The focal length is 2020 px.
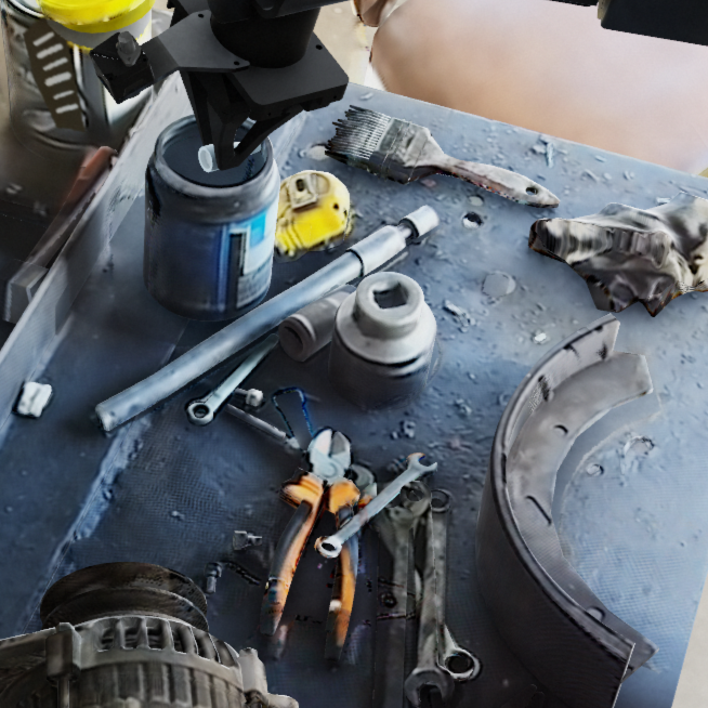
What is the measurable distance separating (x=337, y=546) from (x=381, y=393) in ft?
0.421

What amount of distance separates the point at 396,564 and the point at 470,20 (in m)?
0.913

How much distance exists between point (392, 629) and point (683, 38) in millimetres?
376

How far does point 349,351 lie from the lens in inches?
49.94

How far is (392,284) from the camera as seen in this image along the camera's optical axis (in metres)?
1.270

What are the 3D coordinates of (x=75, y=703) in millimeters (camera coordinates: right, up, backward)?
(-129, -162, -936)

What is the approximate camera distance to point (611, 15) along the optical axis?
3.677 feet

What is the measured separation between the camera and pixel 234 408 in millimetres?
1279

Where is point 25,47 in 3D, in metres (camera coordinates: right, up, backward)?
(-0.217, 0.202, -1.335)

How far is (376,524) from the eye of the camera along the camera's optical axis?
122.8cm

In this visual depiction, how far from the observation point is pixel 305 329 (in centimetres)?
129.5

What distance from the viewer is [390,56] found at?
201.4cm

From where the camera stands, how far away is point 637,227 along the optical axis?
4.539 ft

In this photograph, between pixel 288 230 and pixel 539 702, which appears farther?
pixel 288 230

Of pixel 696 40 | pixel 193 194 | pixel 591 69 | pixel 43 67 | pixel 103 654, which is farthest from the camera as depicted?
pixel 591 69

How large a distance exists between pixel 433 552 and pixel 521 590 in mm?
83

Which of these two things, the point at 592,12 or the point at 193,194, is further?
the point at 592,12

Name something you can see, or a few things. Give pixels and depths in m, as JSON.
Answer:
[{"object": "brake shoe", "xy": [521, 508], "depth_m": 1.202}, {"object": "open spanner", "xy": [423, 654], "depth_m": 1.165}, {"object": "large socket", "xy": [369, 365], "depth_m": 1.267}, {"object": "long spanner", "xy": [388, 528], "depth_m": 1.226}, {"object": "long metal bar", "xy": [121, 408], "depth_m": 1.247}]
